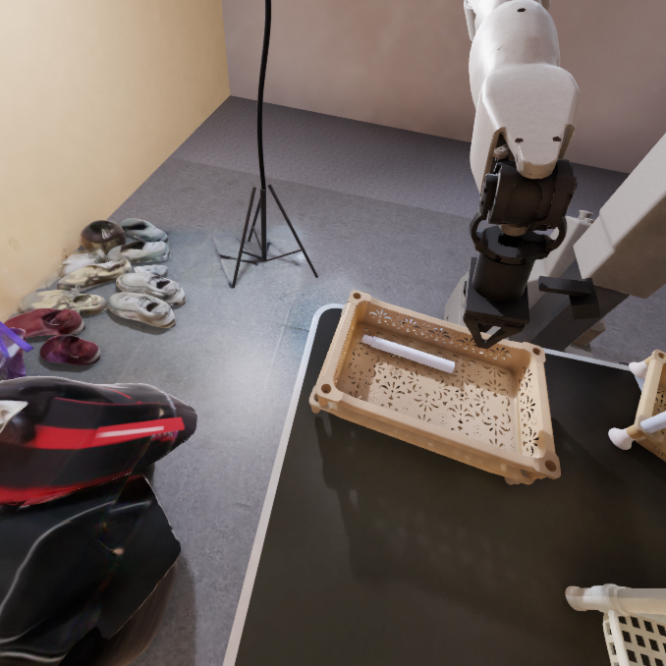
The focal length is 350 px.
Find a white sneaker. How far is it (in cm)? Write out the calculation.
Location: (148, 305)
Edge pixels: (108, 298), (174, 316)
Apparent span = sqrt((174 - 108)**2 + (316 - 298)**2) = 68 px
Physical span ~ 29.6 cm
Distance from the camera = focal length * physical span / apparent span = 350 * 29.6 / 68 = 152.4 cm
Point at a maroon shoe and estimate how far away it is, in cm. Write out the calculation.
Location: (79, 352)
Edge pixels: (42, 346), (100, 353)
Apparent span = sqrt((100 - 42)**2 + (353 - 346)**2) = 58 px
Physical span ~ 20.6 cm
Distance from the camera = focal length * physical span / apparent span = 350 * 20.6 / 58 = 124.3 cm
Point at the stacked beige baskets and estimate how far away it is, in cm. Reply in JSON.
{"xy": [359, 302], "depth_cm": 57.4}
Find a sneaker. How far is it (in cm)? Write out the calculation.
Location: (140, 252)
Edge pixels: (108, 253), (168, 249)
Apparent span = sqrt((168 - 108)**2 + (253 - 249)**2) = 60 px
Physical span ~ 27.2 cm
Distance from the camera = focal length * physical span / apparent span = 350 * 27.2 / 60 = 158.7 cm
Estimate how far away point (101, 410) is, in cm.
74.9
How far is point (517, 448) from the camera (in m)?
0.49
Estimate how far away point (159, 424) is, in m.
0.76
